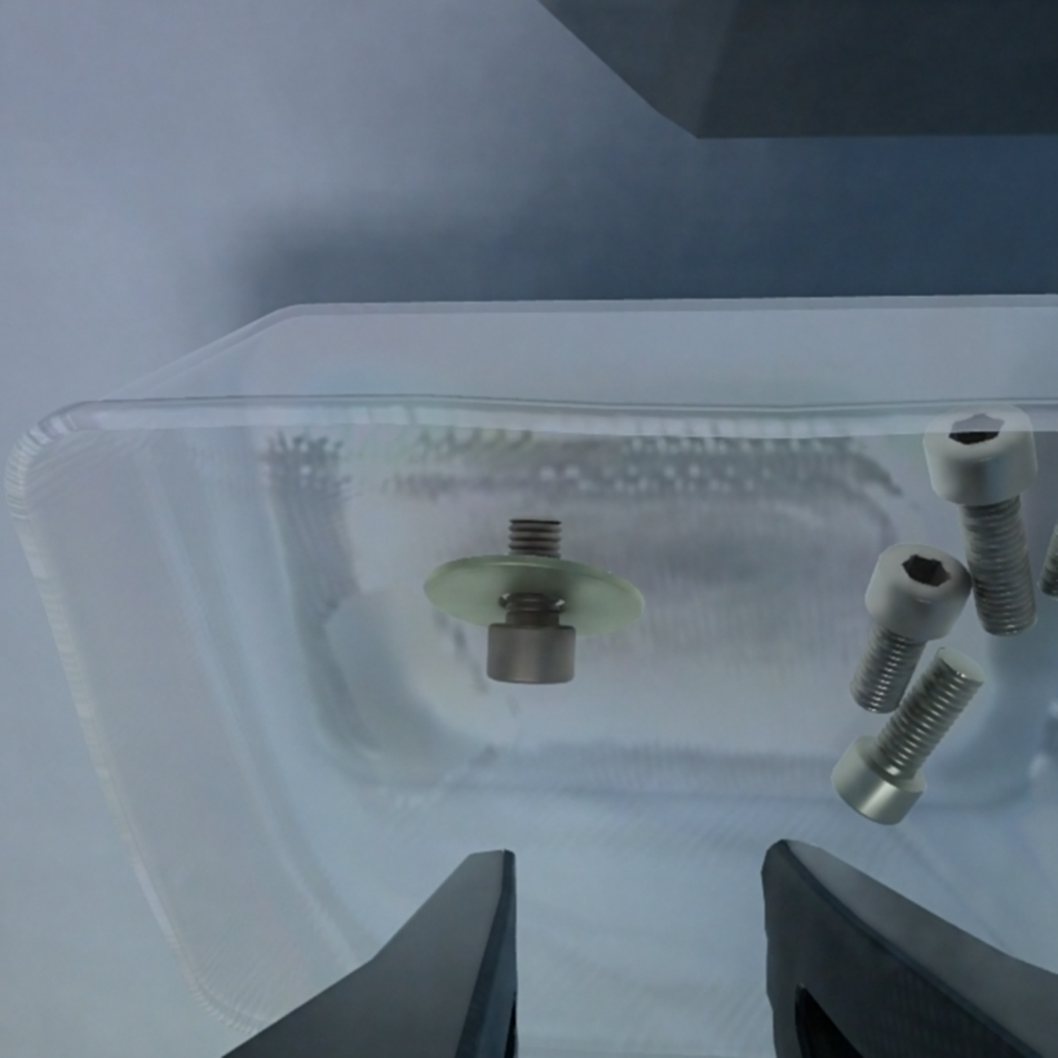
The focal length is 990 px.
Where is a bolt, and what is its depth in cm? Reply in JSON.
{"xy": [535, 652], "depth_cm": 13.9}
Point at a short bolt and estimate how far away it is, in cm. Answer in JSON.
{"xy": [909, 588], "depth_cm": 13.6}
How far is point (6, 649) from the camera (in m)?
0.180
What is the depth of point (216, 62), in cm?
12.3
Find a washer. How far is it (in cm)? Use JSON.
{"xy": [458, 583], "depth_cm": 13.9}
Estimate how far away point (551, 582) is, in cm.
13.5
